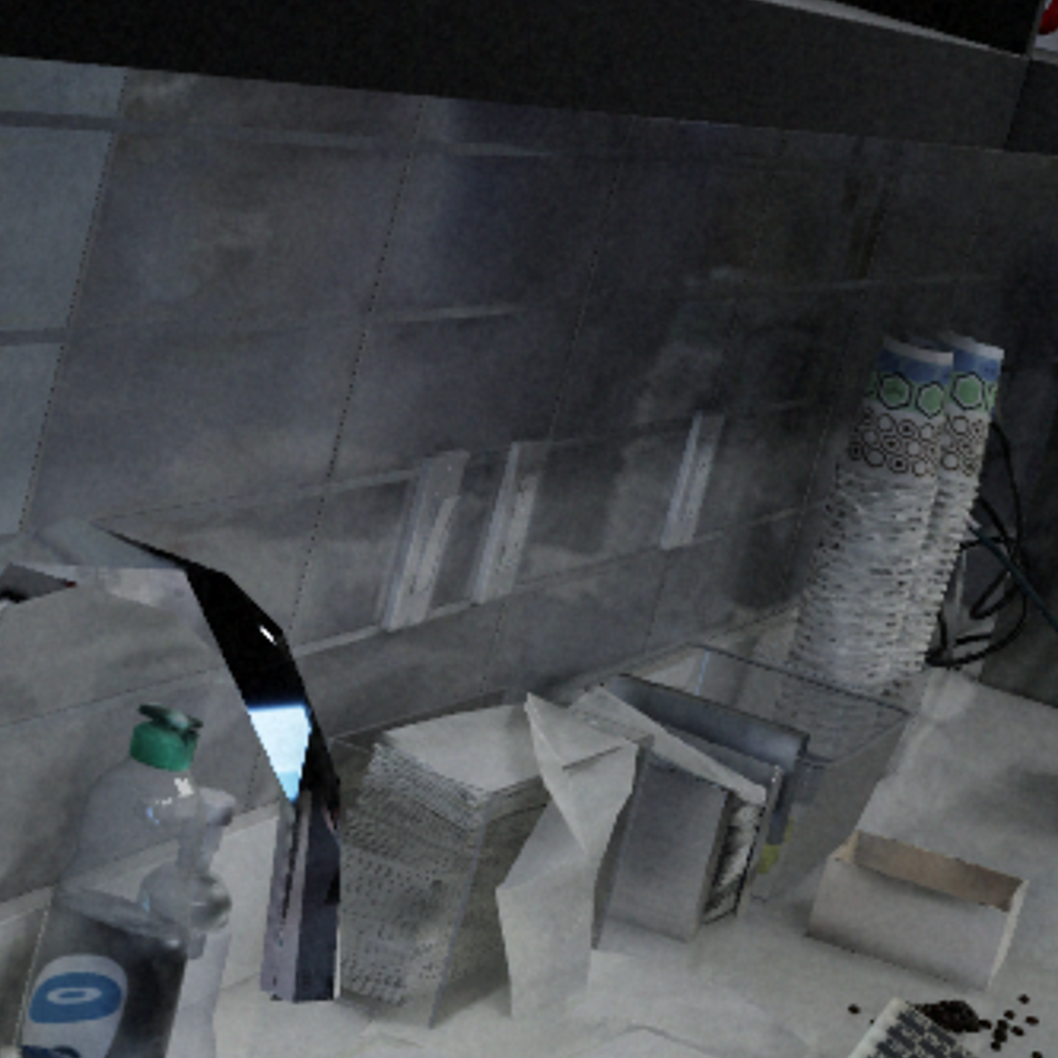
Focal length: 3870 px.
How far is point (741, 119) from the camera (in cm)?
159.5
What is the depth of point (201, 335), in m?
2.019
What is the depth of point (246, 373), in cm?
209.4
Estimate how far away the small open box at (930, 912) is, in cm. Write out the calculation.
Physical span ≈ 14.2 cm
Endpoints: (823, 879), (1009, 937)
Apparent span = √((1009 − 823)² + (937 − 879)²) = 195 px
Depth = focal length × physical span / apparent span = 3870 × 14.2 / 195 = 281.8 cm
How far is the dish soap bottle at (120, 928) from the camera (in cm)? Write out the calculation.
Physical span ≈ 7.6 cm
Endpoints: (48, 910), (190, 946)
Apparent span = √((190 − 48)² + (946 − 910)²) = 146 px
Depth = focal length × physical span / apparent span = 3870 × 7.6 / 146 = 201.5 cm
